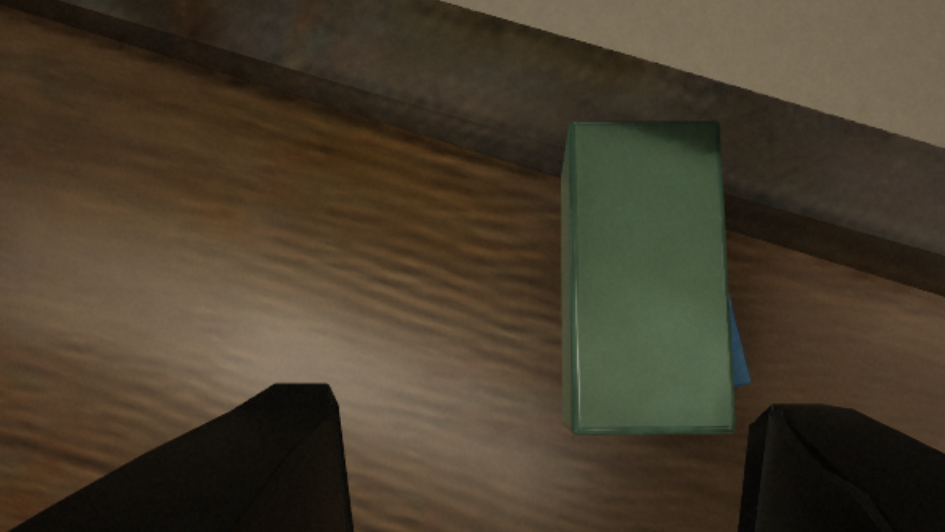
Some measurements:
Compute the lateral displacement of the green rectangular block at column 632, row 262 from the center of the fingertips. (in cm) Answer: 1.7 right
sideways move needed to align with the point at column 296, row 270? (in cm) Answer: 6.9 left
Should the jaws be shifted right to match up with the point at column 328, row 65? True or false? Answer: False
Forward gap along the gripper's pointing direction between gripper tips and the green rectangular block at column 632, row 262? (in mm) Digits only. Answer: 42
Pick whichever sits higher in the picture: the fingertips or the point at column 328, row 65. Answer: The point at column 328, row 65
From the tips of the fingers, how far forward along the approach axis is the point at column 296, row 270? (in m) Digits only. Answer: 0.101
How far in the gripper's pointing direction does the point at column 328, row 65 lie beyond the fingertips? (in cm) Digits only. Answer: 12.8
